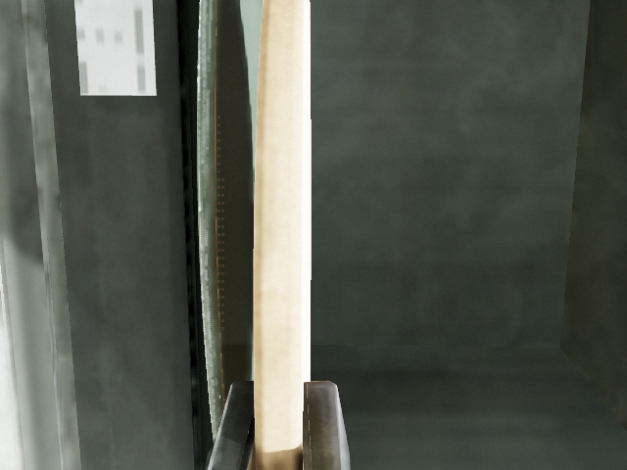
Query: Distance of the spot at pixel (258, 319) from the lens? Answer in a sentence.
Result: The depth is 12.7 centimetres.
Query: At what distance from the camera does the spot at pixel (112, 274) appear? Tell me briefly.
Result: About 22.6 centimetres from the camera.
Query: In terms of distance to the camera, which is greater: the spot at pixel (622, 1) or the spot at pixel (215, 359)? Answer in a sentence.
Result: The spot at pixel (622, 1), it's more distant.
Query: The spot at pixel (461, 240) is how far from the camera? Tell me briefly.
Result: Depth: 63.3 centimetres.
